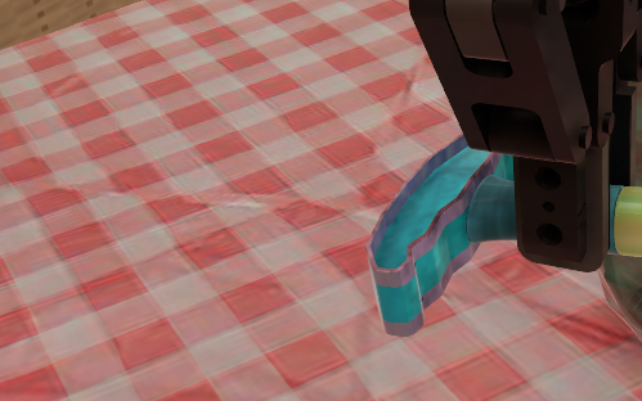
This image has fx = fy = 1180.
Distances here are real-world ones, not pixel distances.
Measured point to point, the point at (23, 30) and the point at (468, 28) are 114 centimetres apart.
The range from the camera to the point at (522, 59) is 22 centimetres.
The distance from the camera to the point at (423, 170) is 33 centimetres.
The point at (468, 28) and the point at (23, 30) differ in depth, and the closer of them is the point at (468, 28).
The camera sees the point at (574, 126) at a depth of 25 centimetres.
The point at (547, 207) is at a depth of 29 centimetres.
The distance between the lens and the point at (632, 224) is 29 centimetres.
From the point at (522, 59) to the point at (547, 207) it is 7 centimetres.
